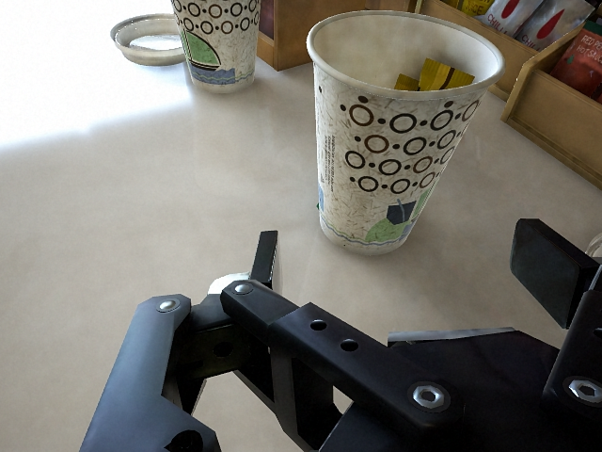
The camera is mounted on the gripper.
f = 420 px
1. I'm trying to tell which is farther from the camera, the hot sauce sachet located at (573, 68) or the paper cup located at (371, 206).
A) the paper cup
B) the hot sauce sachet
B) the hot sauce sachet
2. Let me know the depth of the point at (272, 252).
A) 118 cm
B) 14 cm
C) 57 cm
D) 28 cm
B) 14 cm
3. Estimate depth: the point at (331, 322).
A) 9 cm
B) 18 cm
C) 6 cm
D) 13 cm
A) 9 cm
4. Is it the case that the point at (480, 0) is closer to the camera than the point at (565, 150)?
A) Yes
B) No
B) No
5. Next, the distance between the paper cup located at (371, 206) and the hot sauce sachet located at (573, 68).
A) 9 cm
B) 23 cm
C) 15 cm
B) 23 cm
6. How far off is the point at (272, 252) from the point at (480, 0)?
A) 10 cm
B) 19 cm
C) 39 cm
C) 39 cm
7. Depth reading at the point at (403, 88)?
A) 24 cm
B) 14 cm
A) 24 cm
